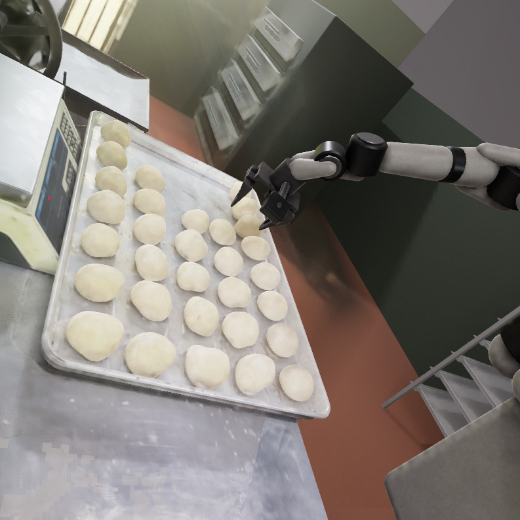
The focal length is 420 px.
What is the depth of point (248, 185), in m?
0.782
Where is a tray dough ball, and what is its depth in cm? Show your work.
Location: (99, 209)
Edges: (87, 206), (125, 206)
Span in the image = 125 - 87 = 38 px
True span ~ 6.3 cm
Distance = focal length * true span / span in the image = 420 * 6.3 / 38 = 69.6 cm
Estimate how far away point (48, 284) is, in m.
0.604
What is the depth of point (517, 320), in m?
0.667
